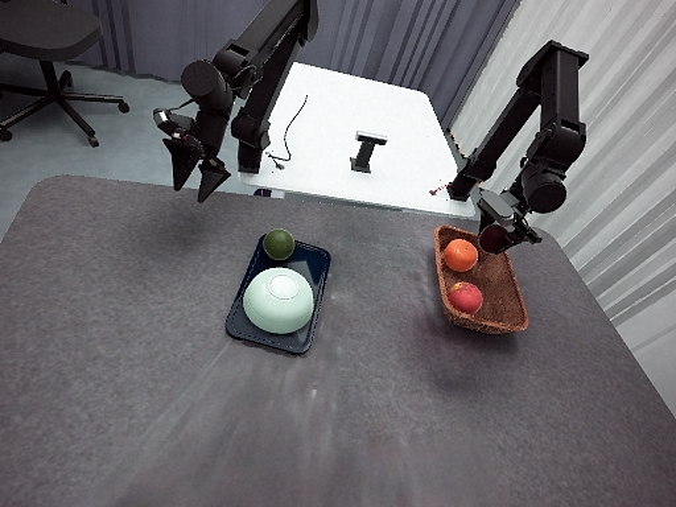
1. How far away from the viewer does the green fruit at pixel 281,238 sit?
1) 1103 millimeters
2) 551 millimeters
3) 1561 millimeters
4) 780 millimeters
4
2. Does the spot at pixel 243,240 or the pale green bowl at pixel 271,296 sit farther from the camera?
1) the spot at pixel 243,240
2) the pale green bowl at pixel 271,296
1
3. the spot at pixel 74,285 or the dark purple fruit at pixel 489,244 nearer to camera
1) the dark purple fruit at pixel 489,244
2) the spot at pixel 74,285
2
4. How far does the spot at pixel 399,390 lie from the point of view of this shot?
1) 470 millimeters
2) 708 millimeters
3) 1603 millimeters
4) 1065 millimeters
2
